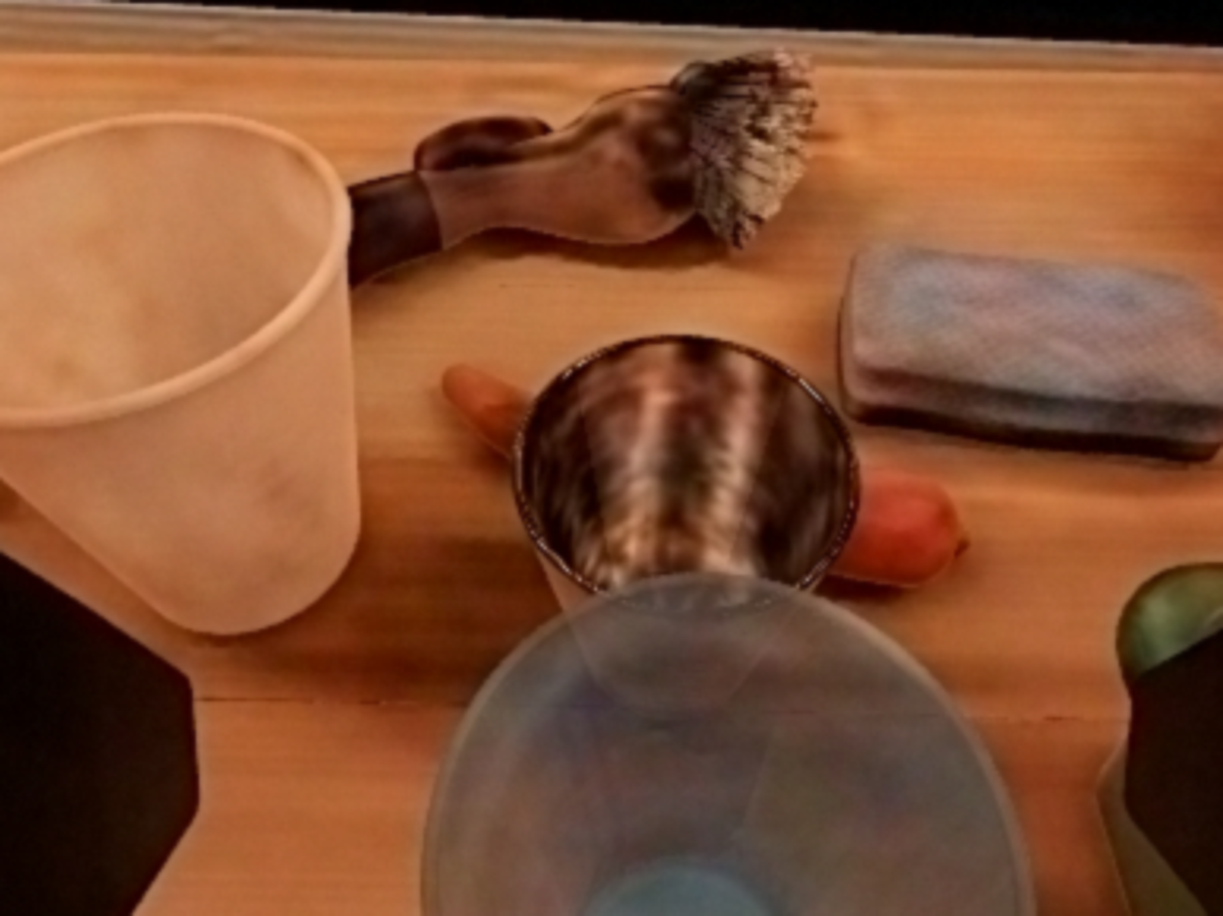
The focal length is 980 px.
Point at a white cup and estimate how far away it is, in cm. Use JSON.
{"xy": [225, 437], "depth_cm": 18.6}
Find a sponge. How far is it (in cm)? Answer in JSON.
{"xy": [1057, 364], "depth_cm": 28.3}
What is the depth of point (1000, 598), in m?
0.261
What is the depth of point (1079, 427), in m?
0.285
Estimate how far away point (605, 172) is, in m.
0.327
